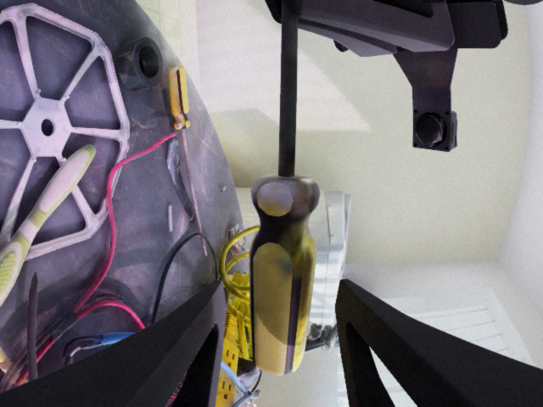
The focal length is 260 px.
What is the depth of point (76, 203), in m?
0.128
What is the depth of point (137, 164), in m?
0.193
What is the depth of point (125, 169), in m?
0.178
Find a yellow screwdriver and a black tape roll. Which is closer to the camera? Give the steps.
Yellow screwdriver: at (286, 231), depth: about 5.9 cm
Black tape roll: at (133, 81), depth: about 16.2 cm
Comparison: 5.9 < 16.2
Answer: yellow screwdriver
